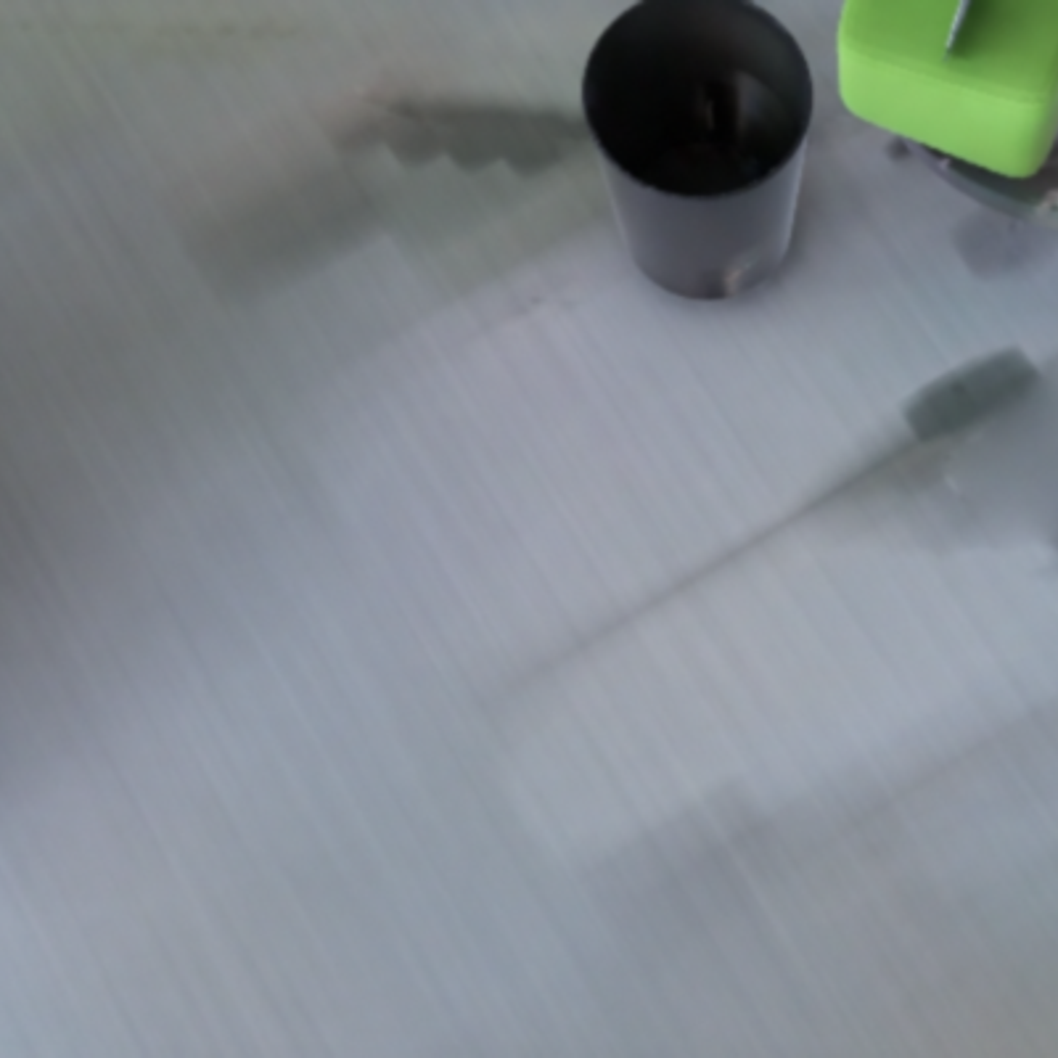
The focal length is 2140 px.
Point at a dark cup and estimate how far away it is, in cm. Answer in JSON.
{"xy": [699, 181], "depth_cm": 90.6}
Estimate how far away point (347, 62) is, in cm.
93.5
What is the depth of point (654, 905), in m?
0.825
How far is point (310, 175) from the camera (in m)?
0.919
